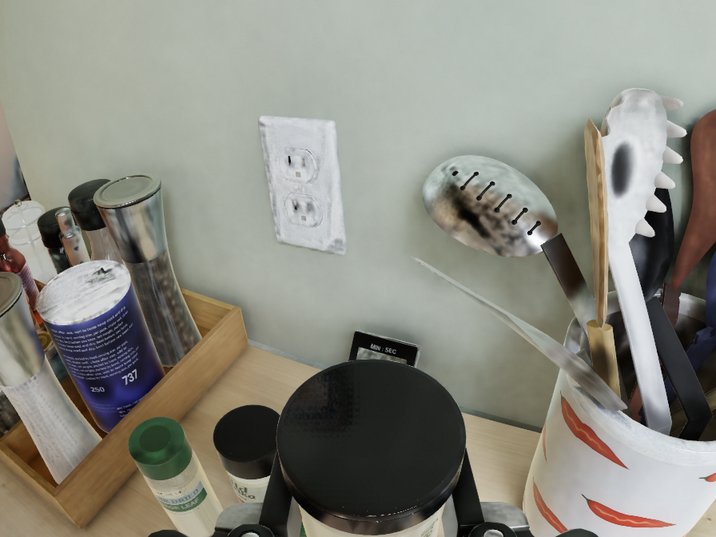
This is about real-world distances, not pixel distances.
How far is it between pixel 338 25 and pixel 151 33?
0.184m

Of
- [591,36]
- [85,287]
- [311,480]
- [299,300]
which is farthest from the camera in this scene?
[299,300]

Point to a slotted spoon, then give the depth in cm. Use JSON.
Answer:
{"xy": [456, 191], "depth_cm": 30.8}

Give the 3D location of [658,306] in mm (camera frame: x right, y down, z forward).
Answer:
(186, 24, 293)

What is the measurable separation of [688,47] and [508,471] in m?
0.346

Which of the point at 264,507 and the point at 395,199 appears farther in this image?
the point at 395,199

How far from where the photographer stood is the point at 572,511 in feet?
0.960

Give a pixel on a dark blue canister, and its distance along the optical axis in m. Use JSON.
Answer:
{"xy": [104, 348], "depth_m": 0.390}

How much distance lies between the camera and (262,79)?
38.2 centimetres

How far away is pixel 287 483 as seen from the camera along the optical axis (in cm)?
13.0

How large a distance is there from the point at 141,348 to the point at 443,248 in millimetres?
264

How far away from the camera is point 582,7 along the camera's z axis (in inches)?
10.17

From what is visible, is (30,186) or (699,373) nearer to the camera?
(699,373)

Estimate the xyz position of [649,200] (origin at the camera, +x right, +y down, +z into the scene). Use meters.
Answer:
(0.168, -0.038, 0.273)

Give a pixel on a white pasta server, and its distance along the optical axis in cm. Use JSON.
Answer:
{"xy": [634, 177], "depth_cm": 27.4}

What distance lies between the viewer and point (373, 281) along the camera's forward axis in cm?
44.4

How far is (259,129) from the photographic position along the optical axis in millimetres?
404

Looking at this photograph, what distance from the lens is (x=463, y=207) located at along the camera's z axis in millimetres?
303

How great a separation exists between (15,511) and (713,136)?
0.607m

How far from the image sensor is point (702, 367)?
31.6cm
